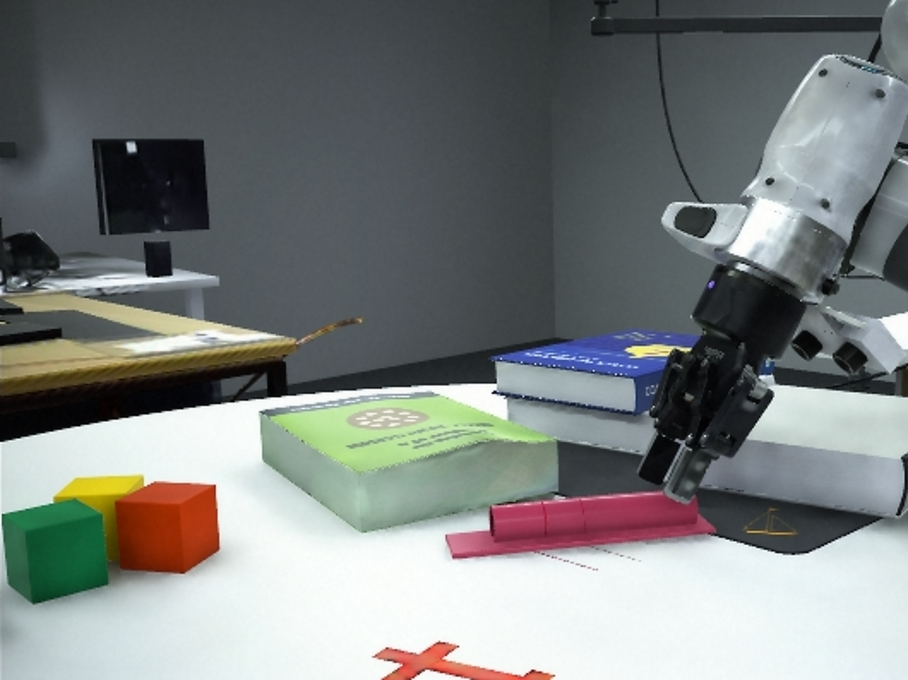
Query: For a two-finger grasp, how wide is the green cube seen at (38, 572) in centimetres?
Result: about 6.7 cm
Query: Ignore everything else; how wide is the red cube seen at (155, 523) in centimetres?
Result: about 7.0 cm
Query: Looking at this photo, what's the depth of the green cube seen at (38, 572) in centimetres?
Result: about 72.3 cm
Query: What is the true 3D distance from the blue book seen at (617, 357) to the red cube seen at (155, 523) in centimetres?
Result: about 51.1 cm
